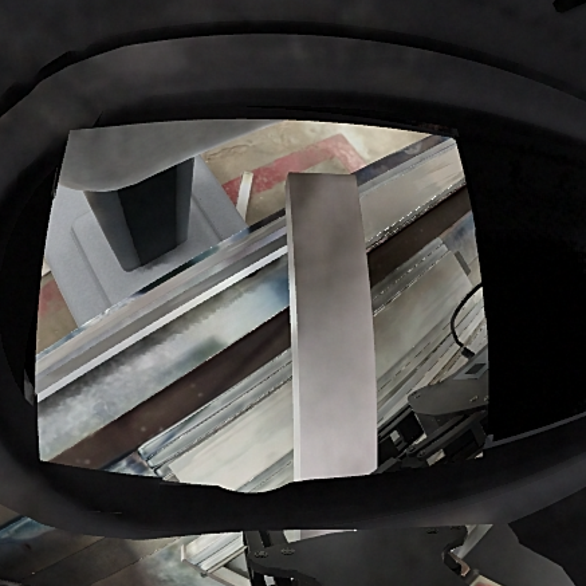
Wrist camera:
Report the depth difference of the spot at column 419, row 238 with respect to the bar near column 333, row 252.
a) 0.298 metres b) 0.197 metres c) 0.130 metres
b
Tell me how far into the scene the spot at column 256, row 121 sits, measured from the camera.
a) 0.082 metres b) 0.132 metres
b
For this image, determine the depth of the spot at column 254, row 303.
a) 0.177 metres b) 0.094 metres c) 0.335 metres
c
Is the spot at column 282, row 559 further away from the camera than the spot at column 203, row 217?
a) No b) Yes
a
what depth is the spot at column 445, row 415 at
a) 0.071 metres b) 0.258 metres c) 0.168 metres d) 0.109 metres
c
